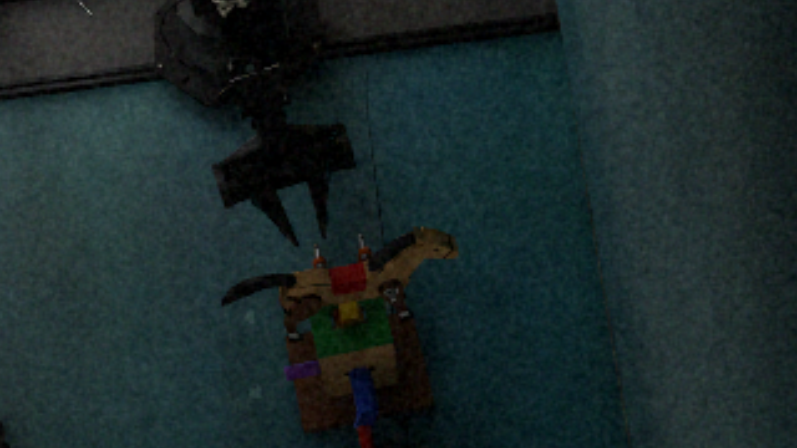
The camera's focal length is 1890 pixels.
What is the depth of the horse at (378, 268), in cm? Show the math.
Physical size ≈ 18.7 cm
Edge pixels: (281, 305), (455, 240)
Apparent size = sqrt((455 - 281)^2 + (305 - 240)^2) = 186 px
Depth = focal length * physical size / apparent size = 1890 * 18.7 / 186 = 190.0 cm
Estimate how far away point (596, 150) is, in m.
2.126
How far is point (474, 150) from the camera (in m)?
2.201
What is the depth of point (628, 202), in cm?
195.7
